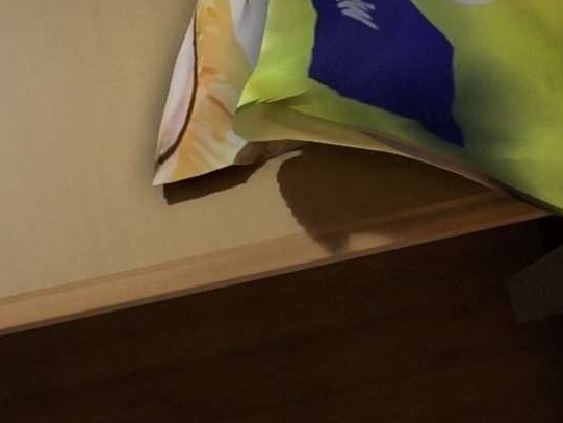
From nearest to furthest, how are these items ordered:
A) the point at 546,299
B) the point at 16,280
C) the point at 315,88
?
the point at 315,88
the point at 16,280
the point at 546,299

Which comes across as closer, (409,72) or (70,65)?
(409,72)

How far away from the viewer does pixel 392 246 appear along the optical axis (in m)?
0.463

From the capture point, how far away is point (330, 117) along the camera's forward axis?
393 mm

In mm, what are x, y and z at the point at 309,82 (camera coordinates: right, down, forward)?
(9, -39, 389)

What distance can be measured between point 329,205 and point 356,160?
0.064 feet

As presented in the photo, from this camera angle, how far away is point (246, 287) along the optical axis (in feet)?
4.038

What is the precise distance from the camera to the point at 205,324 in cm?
121.9

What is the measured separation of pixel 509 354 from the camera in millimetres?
1238

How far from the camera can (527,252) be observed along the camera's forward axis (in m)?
1.262

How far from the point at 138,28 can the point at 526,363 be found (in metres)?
0.857

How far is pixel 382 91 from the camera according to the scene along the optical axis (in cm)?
39.7

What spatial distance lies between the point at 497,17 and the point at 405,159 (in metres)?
0.066

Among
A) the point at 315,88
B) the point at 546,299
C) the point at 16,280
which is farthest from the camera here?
the point at 546,299

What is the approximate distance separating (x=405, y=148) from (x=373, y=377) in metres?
0.833

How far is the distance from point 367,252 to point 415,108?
0.262 ft

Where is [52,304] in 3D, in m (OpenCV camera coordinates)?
(-0.080, 0.032, 0.439)

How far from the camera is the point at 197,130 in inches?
17.20

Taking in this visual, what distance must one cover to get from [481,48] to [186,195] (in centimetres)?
11.5

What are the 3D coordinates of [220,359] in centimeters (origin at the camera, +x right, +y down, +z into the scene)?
(-5.9, 14.2, 121.3)

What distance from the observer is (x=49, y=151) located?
1.468ft

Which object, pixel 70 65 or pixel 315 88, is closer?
pixel 315 88

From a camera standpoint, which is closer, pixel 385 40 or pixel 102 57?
pixel 385 40
